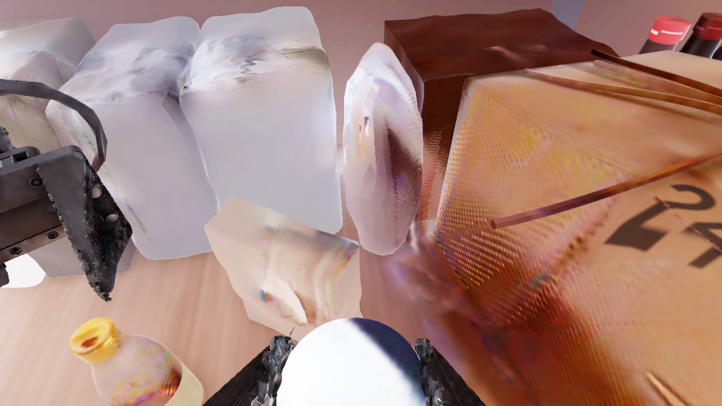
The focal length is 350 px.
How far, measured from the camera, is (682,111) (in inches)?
11.51

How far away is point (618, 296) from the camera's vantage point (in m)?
0.26

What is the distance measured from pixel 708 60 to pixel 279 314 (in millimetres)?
577

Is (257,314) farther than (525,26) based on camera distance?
No

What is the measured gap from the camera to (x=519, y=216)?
7.76 inches

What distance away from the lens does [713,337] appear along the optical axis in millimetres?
209

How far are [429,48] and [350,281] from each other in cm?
36.2

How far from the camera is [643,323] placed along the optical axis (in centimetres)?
24.9

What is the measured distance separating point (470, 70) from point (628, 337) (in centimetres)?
33.6

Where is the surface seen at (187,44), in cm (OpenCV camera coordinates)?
(-24.8, -22.7, 50.0)

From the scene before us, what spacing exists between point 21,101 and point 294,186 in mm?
316

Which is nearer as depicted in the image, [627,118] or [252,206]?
[627,118]

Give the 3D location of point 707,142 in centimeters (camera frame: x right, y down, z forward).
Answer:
(24.7, -4.3, 25.0)

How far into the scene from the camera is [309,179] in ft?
1.63

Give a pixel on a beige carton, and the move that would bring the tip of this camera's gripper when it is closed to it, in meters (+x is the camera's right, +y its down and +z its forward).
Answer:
(283,254), offset (-0.071, 0.007, 0.237)

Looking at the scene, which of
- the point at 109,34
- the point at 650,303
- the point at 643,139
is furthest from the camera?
the point at 109,34

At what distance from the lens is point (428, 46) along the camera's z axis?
1.718 feet

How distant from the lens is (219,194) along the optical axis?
49.9 cm
